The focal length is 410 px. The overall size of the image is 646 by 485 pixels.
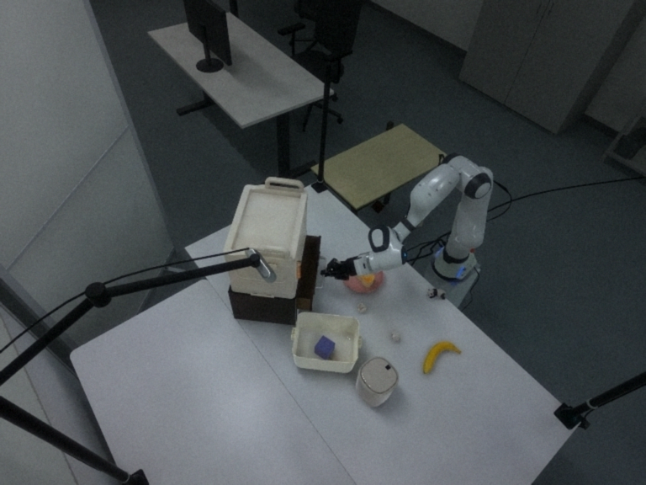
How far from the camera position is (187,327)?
1.694 meters

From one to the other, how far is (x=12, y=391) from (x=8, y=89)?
95.9 centimetres

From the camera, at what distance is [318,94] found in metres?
2.881

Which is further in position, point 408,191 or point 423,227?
point 408,191

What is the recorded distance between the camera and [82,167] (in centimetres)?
175.4

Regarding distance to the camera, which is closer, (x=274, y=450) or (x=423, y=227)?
(x=274, y=450)

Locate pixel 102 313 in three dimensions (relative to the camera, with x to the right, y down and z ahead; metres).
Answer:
(-1.126, 0.362, 2.099)

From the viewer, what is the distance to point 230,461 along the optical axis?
1393 mm

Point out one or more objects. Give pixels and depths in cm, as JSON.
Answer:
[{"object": "dark brown drawer cabinet", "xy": [310, 266], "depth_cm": 176.2}, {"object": "cube", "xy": [324, 351], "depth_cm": 158.8}, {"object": "yellow banana", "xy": [447, 344], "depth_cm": 166.9}, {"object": "beige lidded bin", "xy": [372, 373], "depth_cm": 146.5}, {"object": "cream open box", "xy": [309, 334], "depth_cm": 169.4}]

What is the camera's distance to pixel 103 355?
63.05 inches

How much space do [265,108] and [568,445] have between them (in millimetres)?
2663

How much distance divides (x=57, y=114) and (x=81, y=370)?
3.205 ft

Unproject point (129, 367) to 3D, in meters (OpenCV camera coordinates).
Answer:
(-0.740, 0.479, 1.578)

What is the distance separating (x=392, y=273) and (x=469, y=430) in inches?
28.20

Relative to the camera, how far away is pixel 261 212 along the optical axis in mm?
1528

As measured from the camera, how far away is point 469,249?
1.908 metres

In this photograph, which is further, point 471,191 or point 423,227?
point 423,227

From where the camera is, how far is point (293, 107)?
109.81 inches
